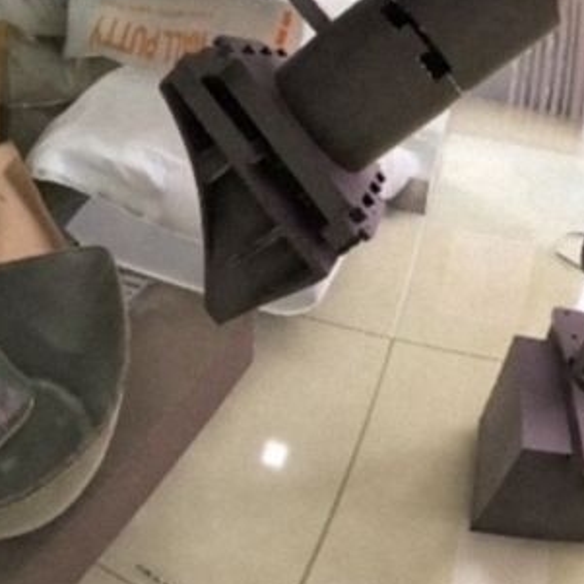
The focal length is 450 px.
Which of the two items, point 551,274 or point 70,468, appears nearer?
point 70,468

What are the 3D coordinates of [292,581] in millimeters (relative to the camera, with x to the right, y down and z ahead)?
(1, 224, 299)

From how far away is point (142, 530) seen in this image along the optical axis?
321 millimetres

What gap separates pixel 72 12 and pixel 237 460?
0.571 m

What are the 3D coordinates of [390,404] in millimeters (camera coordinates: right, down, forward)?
(105, 124, 471)

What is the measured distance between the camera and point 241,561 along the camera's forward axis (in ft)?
1.017

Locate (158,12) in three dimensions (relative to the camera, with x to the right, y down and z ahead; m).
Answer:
(-0.153, -0.305, 0.415)

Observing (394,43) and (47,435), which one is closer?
(394,43)

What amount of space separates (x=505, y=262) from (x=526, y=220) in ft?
0.912

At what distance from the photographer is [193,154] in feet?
0.547

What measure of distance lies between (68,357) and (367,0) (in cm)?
35.0

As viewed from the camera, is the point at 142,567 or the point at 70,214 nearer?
the point at 142,567

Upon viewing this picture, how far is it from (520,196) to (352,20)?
116.1 centimetres

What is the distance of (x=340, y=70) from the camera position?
141 millimetres

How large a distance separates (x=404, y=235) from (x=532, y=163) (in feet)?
3.249

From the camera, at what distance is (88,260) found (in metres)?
0.388

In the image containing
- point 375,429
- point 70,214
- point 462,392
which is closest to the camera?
point 375,429

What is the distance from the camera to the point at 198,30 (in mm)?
408

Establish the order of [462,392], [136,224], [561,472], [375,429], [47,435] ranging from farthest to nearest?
[136,224]
[462,392]
[375,429]
[47,435]
[561,472]

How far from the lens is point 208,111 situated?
15.2 cm

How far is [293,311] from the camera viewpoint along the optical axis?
0.531 meters

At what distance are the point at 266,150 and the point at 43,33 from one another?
0.541m

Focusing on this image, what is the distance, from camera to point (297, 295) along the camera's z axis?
0.506m
